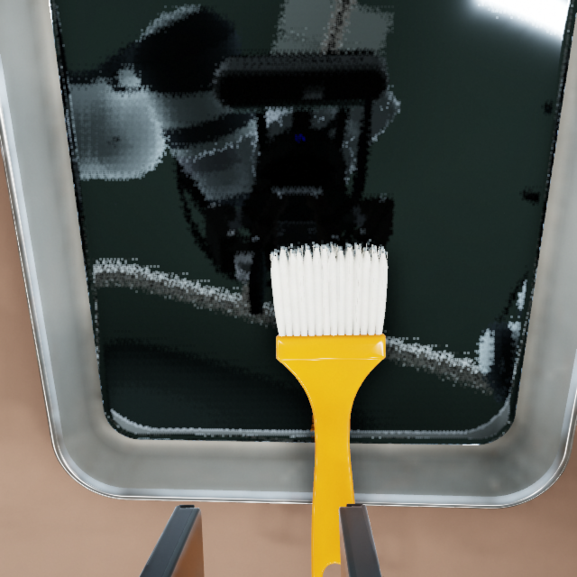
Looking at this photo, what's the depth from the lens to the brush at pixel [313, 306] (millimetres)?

218

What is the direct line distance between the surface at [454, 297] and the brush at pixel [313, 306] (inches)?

2.3

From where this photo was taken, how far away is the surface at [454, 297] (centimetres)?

22.4

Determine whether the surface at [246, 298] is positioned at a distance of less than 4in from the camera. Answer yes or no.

No.

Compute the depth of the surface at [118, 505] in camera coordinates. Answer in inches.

10.5

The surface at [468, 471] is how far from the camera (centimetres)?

23.7

